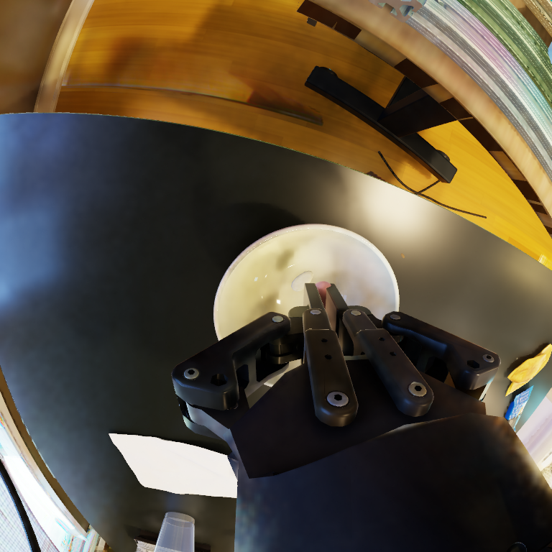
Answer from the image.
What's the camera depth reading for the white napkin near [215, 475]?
32.7 cm

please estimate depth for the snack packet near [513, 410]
31.6 cm

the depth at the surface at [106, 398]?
26.8 cm

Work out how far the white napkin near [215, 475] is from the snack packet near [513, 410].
49.4 cm

